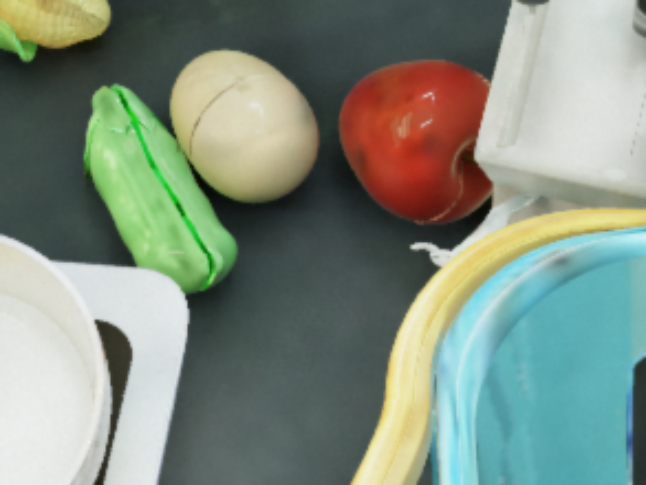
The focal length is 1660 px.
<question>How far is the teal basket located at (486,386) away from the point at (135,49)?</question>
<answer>Roughly 27.1 centimeters in a straight line.</answer>
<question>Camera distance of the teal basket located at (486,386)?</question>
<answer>The camera is 38.4 centimeters from the teal basket located at (486,386).</answer>
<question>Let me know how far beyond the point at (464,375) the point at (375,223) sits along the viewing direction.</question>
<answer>It's 18.3 centimeters deeper.</answer>
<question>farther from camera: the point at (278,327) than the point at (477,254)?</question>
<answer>Yes</answer>
